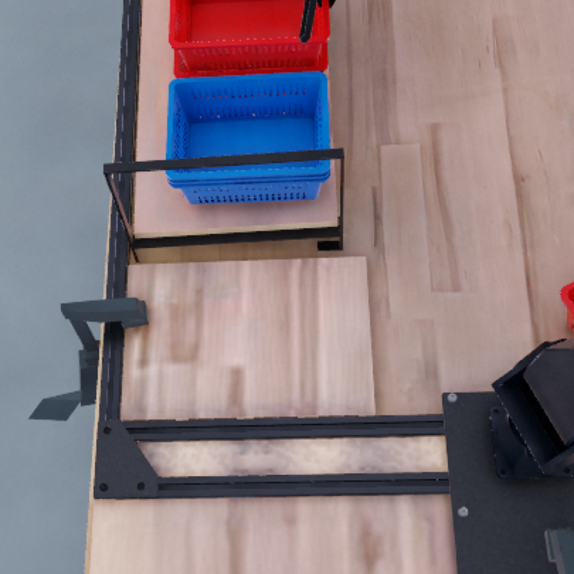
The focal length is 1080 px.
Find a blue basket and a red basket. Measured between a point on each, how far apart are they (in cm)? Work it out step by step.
Blue basket: at (227, 133), depth ≈ 110.4 cm
Red basket: at (261, 29), depth ≈ 111.6 cm
Gap across the image ≈ 11.6 cm
Depth gap = 111.6 − 110.4 = 1.2 cm
Straight-line distance = √(gap across the image² + depth gap²) = √(11.6² + 1.2²) = 11.7 cm
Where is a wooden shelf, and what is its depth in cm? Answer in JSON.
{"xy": [159, 223], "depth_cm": 108.6}
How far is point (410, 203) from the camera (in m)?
1.117
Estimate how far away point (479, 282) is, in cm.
106.9
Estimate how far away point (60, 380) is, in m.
1.877
